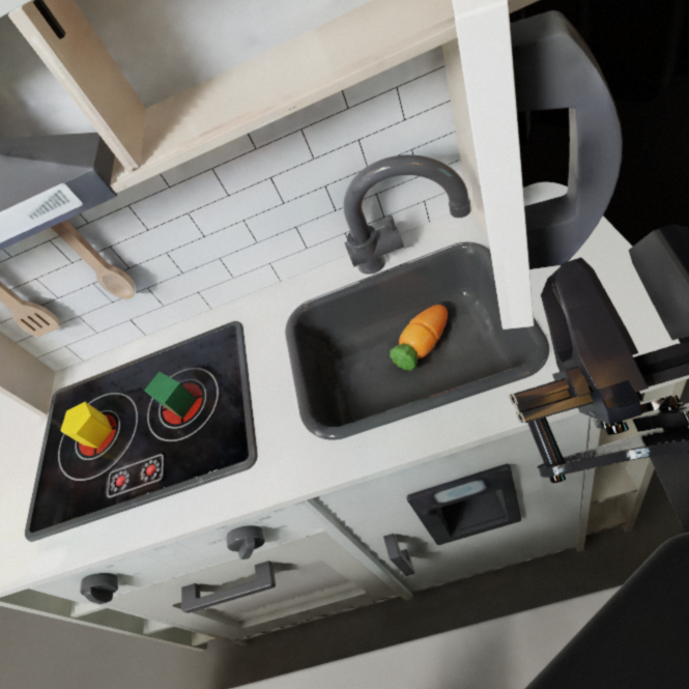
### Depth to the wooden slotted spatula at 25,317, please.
Around 55.8 cm.

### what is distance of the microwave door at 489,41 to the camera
It's roughly 11.6 cm from the lens.

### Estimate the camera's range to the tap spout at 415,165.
Close to 47.5 cm.

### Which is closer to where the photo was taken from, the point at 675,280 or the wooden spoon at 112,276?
The point at 675,280 is closer to the camera.

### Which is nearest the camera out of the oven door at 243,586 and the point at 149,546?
The point at 149,546 is closer.

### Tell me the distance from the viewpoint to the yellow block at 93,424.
Looks like 55.6 cm.

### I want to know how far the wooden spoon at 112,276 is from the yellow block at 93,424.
I get 16.7 cm.

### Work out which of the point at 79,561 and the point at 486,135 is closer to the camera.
The point at 486,135, it seems.

